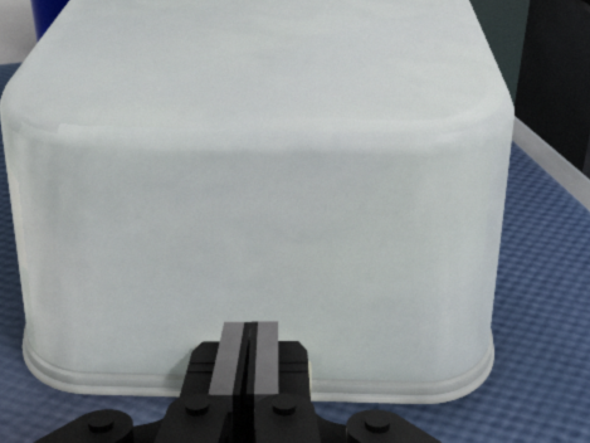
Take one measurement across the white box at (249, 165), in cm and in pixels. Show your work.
True span ≈ 17.5 cm
Edges: (5, 158), (508, 173)
Span in the image = sqrt((508 - 5)^2 + (173 - 158)^2) = 503 px
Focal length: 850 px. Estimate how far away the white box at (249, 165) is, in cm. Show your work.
Distance from the camera = focal length * true span / span in the image = 850 * 17.5 / 503 = 29.6 cm
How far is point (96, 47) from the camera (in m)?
0.337
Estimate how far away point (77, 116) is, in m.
0.286
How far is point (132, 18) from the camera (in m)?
0.364
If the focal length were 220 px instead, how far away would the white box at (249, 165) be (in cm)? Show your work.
Distance from the camera = focal length * true span / span in the image = 220 * 17.5 / 503 = 7.7 cm
